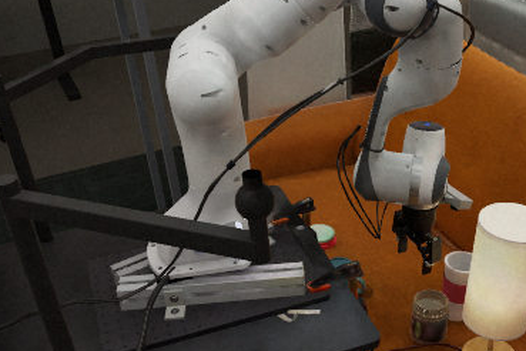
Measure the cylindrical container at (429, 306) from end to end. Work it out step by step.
Real size ≈ 12.5 cm
Endpoints: (429, 290), (429, 343)
Size in the image = 343 - 290 = 53 px
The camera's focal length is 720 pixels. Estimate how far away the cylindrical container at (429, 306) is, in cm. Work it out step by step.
Distance from the camera = focal length * real size / size in the image = 720 * 12.5 / 53 = 169.8 cm
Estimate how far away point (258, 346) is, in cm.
123.0
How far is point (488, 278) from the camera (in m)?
1.42
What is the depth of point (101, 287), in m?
1.36
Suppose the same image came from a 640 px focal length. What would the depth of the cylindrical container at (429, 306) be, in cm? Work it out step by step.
Distance from the camera = focal length * real size / size in the image = 640 * 12.5 / 53 = 150.9 cm
